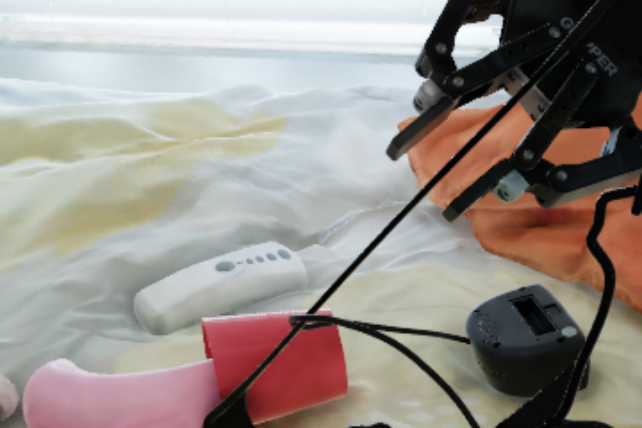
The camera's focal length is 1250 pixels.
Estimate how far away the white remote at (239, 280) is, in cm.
98.4
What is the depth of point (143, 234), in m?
1.07
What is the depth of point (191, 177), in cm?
113.7
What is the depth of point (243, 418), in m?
0.76
